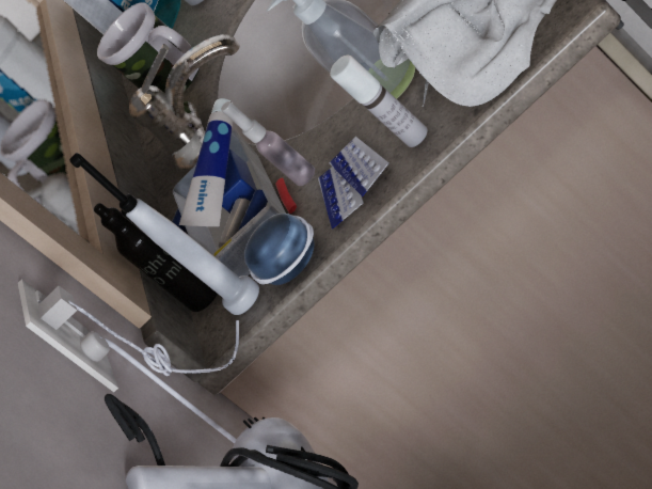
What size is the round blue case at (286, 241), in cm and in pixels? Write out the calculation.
Real size ~ 8.1 cm
Edges: (251, 276), (306, 222)
Size in pixels = sqrt((306 - 251)**2 + (276 - 222)**2) = 77 px
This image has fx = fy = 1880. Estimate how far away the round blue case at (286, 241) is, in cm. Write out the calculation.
Depth = focal length * real size / size in pixels = 1880 * 8.1 / 77 = 197.8 cm
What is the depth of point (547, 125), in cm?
194.1
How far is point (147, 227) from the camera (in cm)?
193.1
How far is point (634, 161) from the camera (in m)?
1.98
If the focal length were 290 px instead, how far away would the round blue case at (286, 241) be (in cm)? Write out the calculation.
Depth = focal length * real size / size in pixels = 290 * 8.1 / 77 = 30.5 cm
